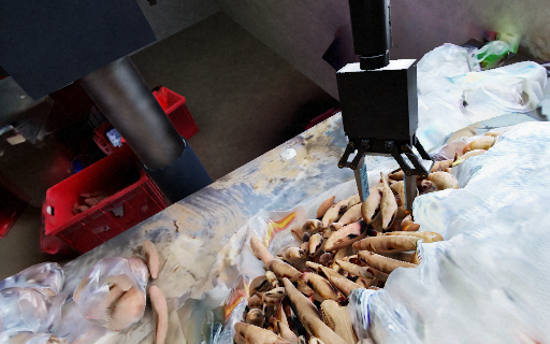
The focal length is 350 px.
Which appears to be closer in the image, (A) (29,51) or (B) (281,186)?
(A) (29,51)

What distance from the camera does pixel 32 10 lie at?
692 mm

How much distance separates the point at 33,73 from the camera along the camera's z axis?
2.465ft

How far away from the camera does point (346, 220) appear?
2.022ft

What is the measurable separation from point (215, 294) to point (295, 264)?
240 millimetres

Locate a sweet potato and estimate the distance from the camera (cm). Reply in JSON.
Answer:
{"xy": [388, 214], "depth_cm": 54.9}

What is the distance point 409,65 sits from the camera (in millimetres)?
422

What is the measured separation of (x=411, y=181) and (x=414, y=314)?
0.18 meters

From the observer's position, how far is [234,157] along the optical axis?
2.34 meters

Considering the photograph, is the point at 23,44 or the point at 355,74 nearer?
the point at 355,74

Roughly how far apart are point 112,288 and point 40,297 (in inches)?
8.08

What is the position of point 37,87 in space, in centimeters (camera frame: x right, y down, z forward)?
(-51.8, -18.4, 76.8)

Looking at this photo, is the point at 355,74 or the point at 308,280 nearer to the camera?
the point at 355,74

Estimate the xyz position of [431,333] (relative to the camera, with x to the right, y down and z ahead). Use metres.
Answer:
(0.174, 0.180, 0.393)

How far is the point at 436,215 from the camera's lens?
0.47 metres

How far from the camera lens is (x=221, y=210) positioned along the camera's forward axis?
36.60 inches

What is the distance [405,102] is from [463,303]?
0.24 metres

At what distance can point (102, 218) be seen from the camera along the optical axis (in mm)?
2010
